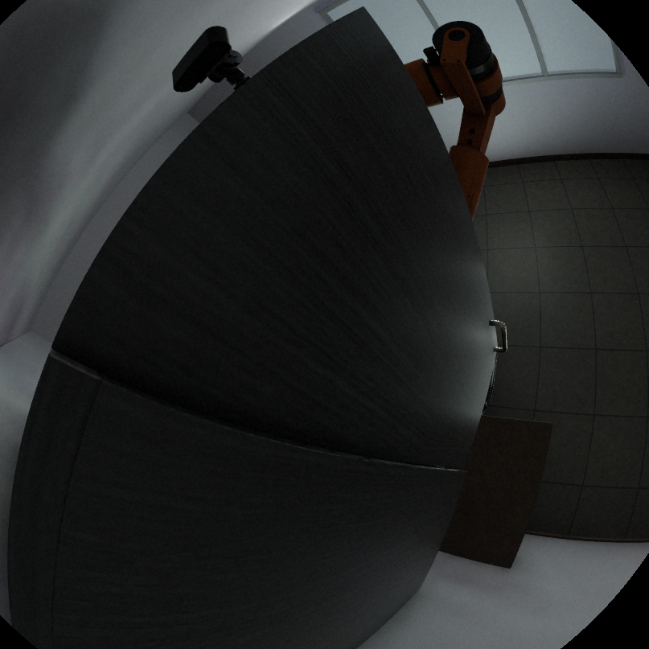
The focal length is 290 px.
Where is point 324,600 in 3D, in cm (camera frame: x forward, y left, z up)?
(13.7, -0.6, -19.2)

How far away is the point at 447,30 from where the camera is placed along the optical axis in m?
0.22

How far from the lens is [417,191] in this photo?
192 millimetres

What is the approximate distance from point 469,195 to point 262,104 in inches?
14.66

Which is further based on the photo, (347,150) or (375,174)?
(375,174)

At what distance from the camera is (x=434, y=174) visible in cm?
21.9

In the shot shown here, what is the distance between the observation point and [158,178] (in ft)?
0.22

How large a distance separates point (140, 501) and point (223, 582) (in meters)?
0.06

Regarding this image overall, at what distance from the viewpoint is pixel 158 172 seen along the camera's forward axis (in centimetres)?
6.6

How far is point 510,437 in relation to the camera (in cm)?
78.0

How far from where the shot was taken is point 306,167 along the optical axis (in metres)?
0.11

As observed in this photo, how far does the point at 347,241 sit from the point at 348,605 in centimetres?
28.5

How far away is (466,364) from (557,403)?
1555 millimetres

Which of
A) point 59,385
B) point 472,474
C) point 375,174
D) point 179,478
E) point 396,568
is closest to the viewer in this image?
point 59,385

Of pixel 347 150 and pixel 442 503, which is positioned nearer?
pixel 347 150

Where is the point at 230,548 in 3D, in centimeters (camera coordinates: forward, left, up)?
(8.3, 3.4, -8.6)

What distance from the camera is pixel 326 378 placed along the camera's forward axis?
134 millimetres
